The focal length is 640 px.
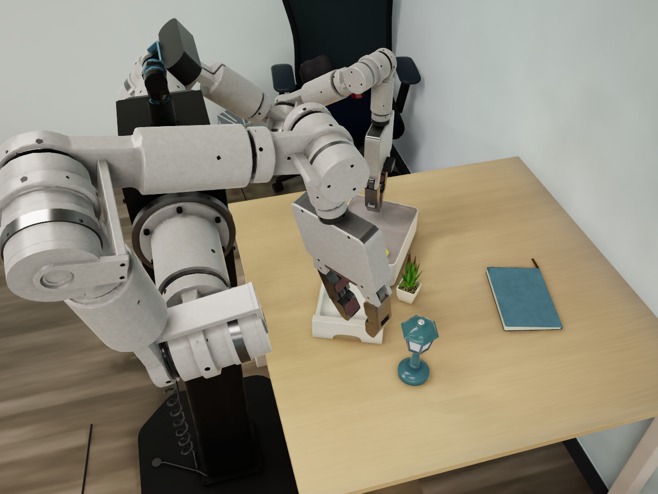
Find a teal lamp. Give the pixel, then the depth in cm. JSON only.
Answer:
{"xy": [416, 371], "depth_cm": 151.2}

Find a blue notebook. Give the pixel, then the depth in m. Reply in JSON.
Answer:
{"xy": [516, 295], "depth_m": 1.706}

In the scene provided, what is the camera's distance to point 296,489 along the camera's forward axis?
6.036ft

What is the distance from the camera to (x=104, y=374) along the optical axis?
8.045ft

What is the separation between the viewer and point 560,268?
5.921ft

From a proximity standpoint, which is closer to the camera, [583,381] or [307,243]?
[307,243]

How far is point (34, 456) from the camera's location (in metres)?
2.199

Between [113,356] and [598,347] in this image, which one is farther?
[113,356]

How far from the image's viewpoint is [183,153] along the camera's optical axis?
679 millimetres

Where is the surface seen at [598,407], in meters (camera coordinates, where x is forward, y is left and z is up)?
(1.470, -0.618, -0.368)

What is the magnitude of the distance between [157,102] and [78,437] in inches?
61.62

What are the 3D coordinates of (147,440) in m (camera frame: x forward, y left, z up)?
(1.952, 0.554, -0.588)

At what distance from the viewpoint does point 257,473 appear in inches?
73.68

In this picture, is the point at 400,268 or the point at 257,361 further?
the point at 257,361

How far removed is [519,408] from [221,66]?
3.517ft

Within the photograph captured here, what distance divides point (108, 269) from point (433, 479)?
1807 millimetres

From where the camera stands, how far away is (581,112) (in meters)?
1.828

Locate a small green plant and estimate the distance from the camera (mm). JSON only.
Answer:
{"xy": [412, 289], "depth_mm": 1684}

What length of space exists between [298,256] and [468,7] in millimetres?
1214

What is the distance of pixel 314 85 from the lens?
1.601 meters
